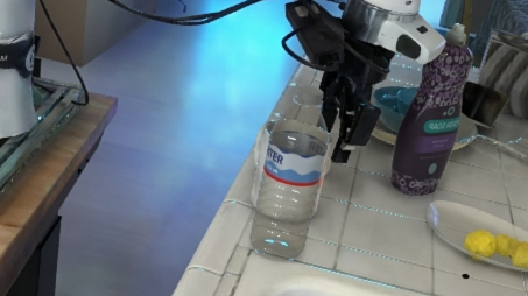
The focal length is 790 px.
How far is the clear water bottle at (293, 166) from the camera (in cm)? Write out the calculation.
Real size ≈ 17.9 cm
Edges: (274, 260), (306, 103)
Apparent size = sqrt((306 - 274)^2 + (260 - 103)^2) = 160 px
Depth = focal length * real size / apparent size = 790 * 17.9 / 160 = 88.4 cm
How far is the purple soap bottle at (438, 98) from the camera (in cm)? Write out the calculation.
Real size ≈ 21.5 cm
Edges: (407, 194), (457, 45)
Apparent size = sqrt((457 - 407)^2 + (194 - 45)^2) = 157 px
Depth = focal length * real size / apparent size = 790 * 21.5 / 157 = 108.2 cm
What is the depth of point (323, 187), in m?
1.055
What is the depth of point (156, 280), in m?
2.339
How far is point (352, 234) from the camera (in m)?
0.953
